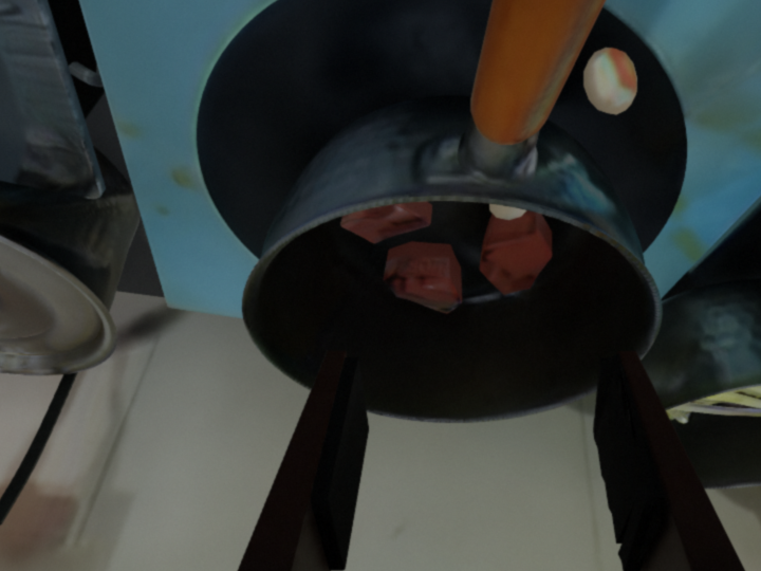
Which way to the small egg seen at (606, 87) from the tool tip, left or right?

right

The gripper tips — how far from the reddish-pink chunk seen at (426, 266)?

18.0 centimetres

Find: distance between gripper tips and the black cable seen at (54, 407).

38.6 centimetres

Is the tool tip left of the point at (293, 43)?

no

how far left or right do the fingers have to go to be in line with the point at (26, 11)

left by 18.1 centimetres

Going 7 centimetres along the direction the fingers point: short of the point at (26, 11) still?

yes

